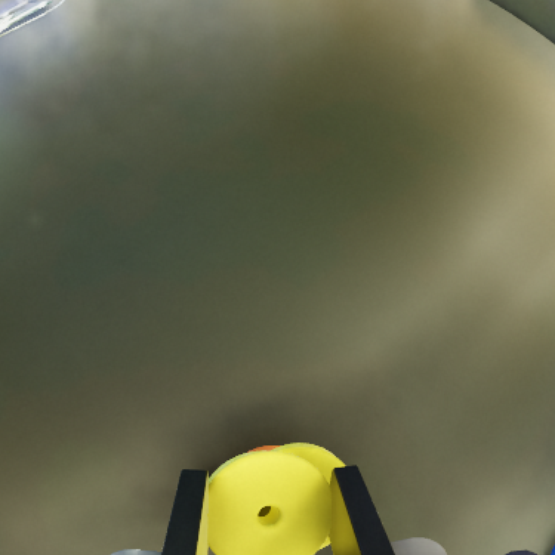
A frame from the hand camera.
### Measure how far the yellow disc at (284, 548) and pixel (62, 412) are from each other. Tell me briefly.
They're about 0.110 m apart.

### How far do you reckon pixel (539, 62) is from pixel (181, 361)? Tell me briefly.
Roughly 0.659 m in a straight line.

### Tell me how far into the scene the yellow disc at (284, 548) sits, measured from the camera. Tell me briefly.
Somewhere near 0.069 m.

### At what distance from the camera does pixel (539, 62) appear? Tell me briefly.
The depth is 0.364 m.

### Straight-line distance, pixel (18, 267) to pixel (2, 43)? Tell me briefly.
0.429 m or so.

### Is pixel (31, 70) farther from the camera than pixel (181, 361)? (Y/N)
Y.

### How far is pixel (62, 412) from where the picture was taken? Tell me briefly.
The camera is 0.119 m from pixel (62, 412).

